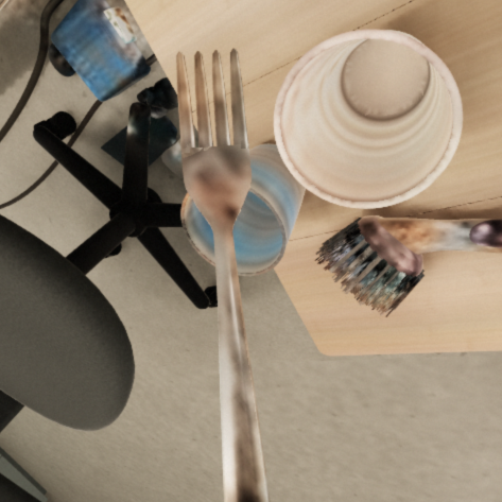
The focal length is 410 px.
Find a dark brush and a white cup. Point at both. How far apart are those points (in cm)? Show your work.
Dark brush: at (399, 247), depth ~ 29.3 cm
White cup: at (377, 153), depth ~ 25.5 cm
Offset across the image ~ 6.8 cm
Depth offset = 29.3 - 25.5 = 3.8 cm
Total distance = sqrt(offset across the image**2 + depth offset**2) = sqrt(6.8**2 + 3.8**2) = 7.8 cm
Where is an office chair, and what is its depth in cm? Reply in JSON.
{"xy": [65, 367], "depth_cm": 60.6}
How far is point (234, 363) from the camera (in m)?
0.116
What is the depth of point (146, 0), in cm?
31.9
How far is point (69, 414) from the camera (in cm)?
71.0
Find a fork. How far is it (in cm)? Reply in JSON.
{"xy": [227, 180], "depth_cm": 14.7}
